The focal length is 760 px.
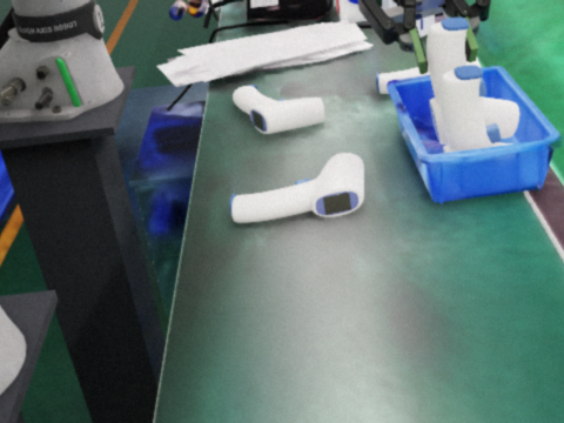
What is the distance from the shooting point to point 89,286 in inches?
48.73

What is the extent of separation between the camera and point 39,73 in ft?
3.458

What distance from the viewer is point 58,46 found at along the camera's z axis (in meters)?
1.057

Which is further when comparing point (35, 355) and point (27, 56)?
point (27, 56)

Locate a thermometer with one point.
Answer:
[260, 105]

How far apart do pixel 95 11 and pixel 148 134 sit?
774 millimetres

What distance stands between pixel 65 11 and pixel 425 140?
530 millimetres

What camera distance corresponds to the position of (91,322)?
4.190 feet

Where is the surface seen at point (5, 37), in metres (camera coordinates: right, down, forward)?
(-0.423, -0.267, 1.145)

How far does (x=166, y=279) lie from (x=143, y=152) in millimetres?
304

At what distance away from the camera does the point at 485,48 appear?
3.990ft

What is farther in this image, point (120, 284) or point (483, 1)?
point (120, 284)

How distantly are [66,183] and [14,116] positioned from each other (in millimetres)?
124

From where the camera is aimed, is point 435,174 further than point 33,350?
Yes

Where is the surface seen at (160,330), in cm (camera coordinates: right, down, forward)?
(-23.4, 22.9, 144.9)

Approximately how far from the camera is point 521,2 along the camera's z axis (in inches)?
54.63

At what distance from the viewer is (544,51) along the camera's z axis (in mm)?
1179

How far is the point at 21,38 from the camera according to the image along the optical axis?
107.0cm
